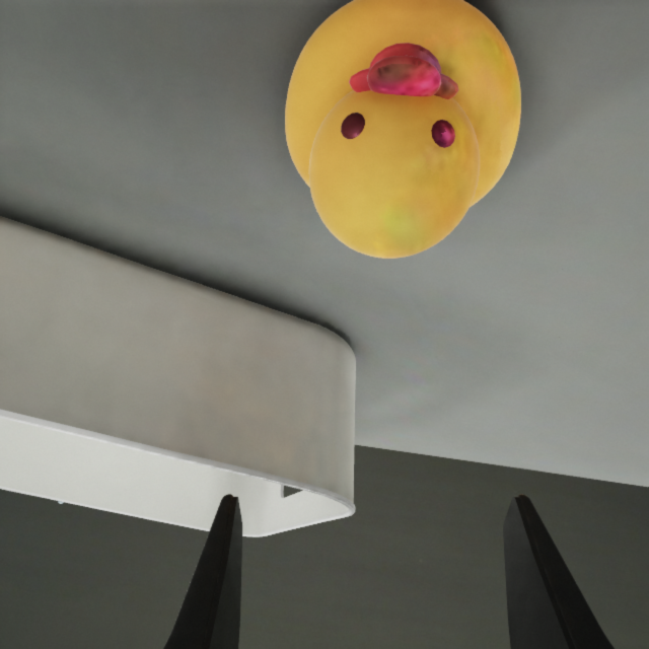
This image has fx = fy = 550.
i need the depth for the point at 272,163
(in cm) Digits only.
19.7
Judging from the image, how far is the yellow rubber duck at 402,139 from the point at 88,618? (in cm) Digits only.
112.0
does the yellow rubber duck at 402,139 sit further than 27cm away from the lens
No.
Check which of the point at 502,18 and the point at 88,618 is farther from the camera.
point at 88,618
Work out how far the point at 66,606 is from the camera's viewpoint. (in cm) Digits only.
98.4
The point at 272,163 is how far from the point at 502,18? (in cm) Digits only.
8.8
